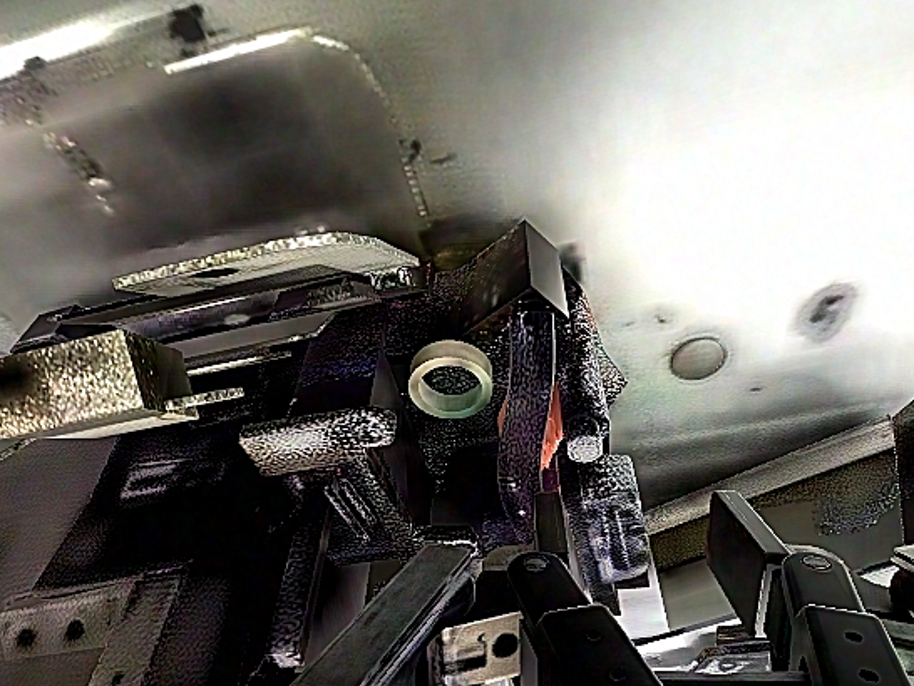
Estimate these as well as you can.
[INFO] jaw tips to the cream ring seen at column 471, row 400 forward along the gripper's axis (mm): 83
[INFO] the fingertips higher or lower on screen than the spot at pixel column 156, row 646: higher
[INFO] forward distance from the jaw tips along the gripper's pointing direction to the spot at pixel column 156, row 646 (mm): 5
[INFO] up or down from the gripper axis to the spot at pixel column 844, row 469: down
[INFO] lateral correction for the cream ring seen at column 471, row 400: left
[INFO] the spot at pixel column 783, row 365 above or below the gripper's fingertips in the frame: above
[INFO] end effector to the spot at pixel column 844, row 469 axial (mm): 178
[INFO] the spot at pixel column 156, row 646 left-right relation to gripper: left
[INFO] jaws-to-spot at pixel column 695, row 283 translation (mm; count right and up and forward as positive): [48, 56, 130]
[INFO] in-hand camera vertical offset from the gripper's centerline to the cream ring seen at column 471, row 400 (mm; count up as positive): 13
